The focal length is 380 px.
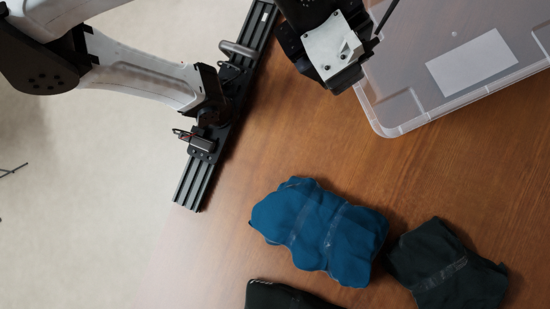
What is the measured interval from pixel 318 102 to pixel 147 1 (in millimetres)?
1430

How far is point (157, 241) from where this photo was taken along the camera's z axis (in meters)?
1.603

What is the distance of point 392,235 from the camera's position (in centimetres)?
63.7

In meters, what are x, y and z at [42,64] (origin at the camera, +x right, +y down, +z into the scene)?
(-0.222, -0.087, 0.360)

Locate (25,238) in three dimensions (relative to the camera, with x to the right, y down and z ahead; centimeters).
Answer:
(-120.0, 40.5, 181.5)

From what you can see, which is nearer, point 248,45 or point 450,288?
point 450,288

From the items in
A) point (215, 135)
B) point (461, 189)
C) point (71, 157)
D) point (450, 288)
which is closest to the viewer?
point (450, 288)

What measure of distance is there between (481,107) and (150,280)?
692 millimetres

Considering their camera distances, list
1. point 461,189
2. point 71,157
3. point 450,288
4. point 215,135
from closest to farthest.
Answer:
1. point 450,288
2. point 461,189
3. point 215,135
4. point 71,157

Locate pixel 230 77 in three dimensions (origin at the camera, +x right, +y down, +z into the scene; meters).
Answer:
(-0.086, -0.151, 0.735)

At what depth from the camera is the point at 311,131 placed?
2.307 ft

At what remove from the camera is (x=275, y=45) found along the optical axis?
749 mm

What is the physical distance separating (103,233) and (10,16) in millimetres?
1558

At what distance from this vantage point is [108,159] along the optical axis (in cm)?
173.6

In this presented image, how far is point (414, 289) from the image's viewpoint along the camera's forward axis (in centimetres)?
59.1

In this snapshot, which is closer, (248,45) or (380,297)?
(380,297)

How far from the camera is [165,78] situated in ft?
1.694

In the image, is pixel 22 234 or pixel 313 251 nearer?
pixel 313 251

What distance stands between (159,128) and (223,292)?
1.118 meters

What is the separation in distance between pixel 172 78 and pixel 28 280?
175.6 centimetres

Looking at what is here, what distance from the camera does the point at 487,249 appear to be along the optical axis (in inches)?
23.35

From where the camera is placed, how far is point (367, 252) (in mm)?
585

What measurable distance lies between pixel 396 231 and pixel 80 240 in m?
1.561
